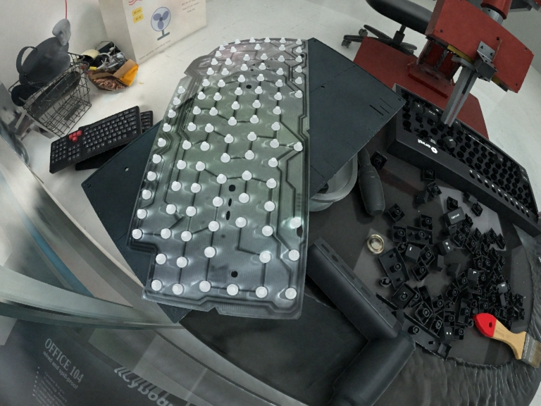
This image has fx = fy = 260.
Does the spot at (x=144, y=25) lie beyond 26 in of the camera? Write 1 for yes and 0 for no.
Answer:
1
Tell me which of the black keyboard bottom case seen at (x=345, y=105) and the spot at (x=91, y=212) is more distant from the lens.
Answer:
The spot at (x=91, y=212)
What's nearer the camera in this picture, the spot at (x=277, y=11) or the spot at (x=229, y=316)?
Answer:
The spot at (x=229, y=316)
